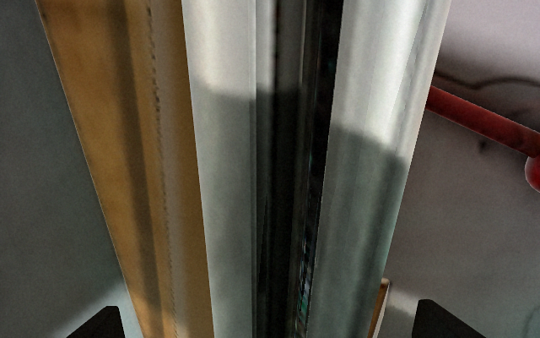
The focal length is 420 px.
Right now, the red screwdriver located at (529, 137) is 4 inches from the gripper tips.
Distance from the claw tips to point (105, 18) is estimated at 3 inches.
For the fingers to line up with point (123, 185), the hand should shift 2 inches to the left.
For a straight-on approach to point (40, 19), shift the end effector 2 inches to the left and 3 inches up.
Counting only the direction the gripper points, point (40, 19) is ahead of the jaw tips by 2 inches.
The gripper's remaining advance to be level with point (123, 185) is 2 inches.
